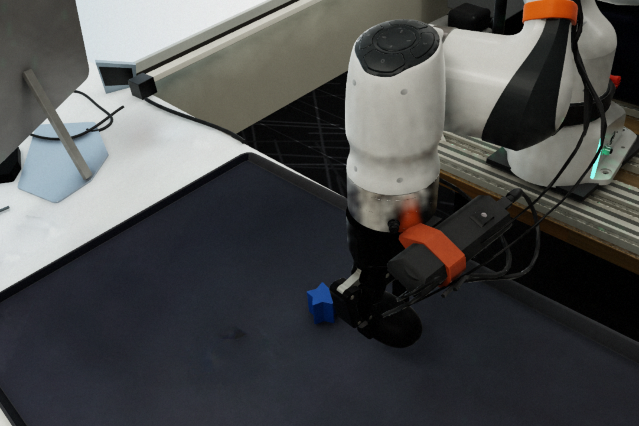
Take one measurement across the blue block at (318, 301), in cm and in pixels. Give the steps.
True size ≈ 4.7 cm
Edges: (315, 289), (325, 321)
Apparent size = √((325 - 315)² + (321 - 289)²) = 34 px
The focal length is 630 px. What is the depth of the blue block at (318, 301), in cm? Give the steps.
Depth = focal length · true size / apparent size = 630 · 4.7 / 34 = 87.1 cm
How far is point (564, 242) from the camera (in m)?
1.65
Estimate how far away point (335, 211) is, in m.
1.04
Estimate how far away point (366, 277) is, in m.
0.66
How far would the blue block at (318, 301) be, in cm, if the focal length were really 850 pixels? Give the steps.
Depth = focal length · true size / apparent size = 850 · 4.7 / 34 = 117.5 cm
